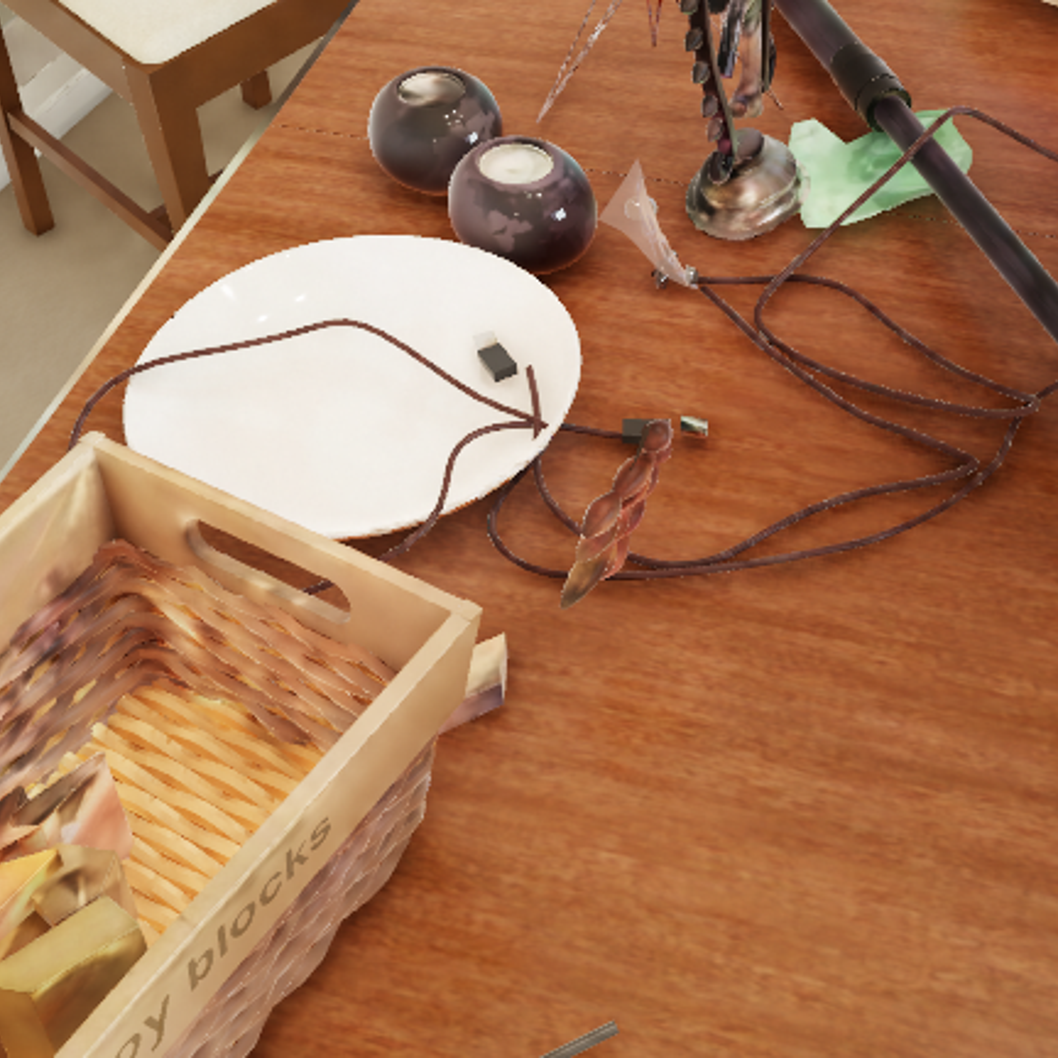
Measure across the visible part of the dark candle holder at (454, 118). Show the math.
True size: about 7.2 cm
Edges: (384, 171), (477, 78)
Size in pixels = sqrt((477 - 384)^2 + (171 - 78)^2) = 132 px
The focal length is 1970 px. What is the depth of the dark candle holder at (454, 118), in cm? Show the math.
Distance = focal length * true size / size in pixels = 1970 * 7.2 / 132 = 107.5 cm
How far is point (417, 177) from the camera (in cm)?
107.8
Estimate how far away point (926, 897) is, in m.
0.762
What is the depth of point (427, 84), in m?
1.088
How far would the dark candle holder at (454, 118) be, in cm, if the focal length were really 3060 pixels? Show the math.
Distance = focal length * true size / size in pixels = 3060 * 7.2 / 132 = 166.9 cm
